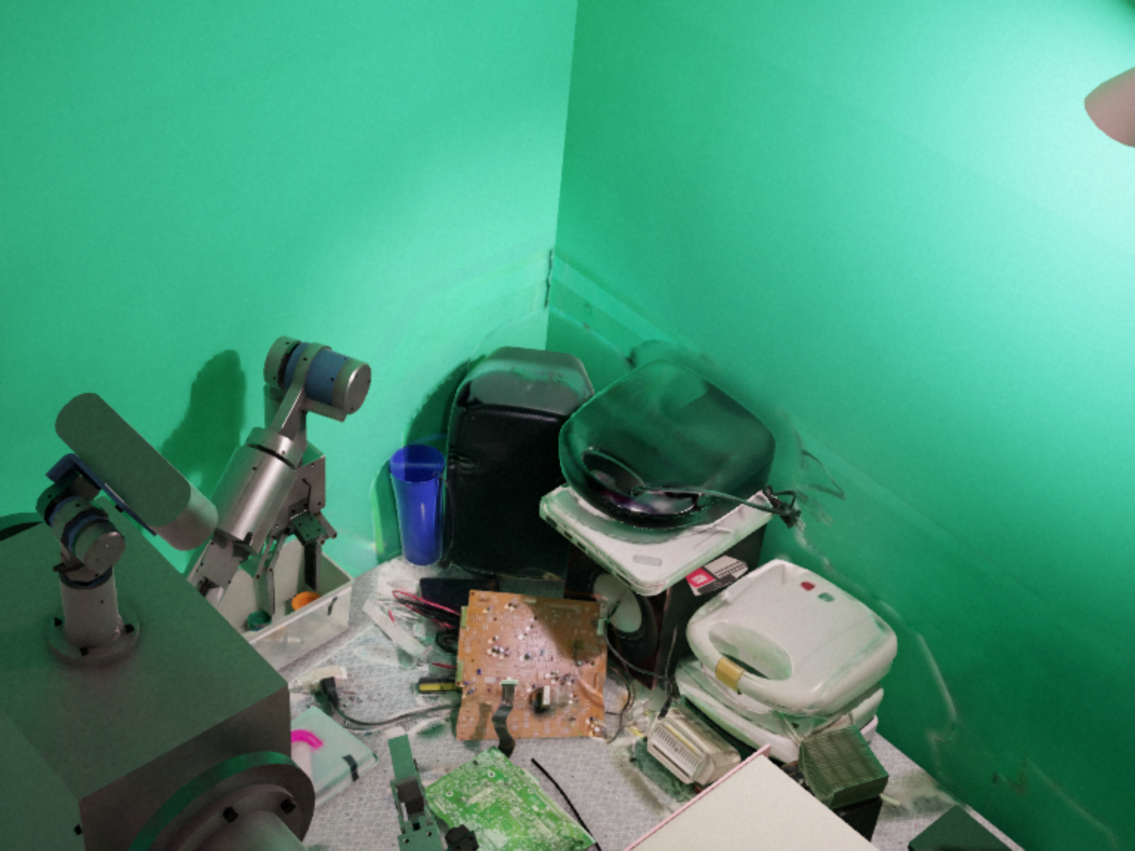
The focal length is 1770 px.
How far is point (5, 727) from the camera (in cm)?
131.8
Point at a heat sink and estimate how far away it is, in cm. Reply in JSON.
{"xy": [838, 774], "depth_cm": 190.7}
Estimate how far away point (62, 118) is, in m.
1.665
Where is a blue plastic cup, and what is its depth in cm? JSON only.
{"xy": [423, 476], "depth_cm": 233.1}
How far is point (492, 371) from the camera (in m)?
2.216
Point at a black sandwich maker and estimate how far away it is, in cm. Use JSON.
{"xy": [656, 411], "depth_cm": 209.5}
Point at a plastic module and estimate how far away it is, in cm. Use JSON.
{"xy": [690, 761], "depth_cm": 205.7}
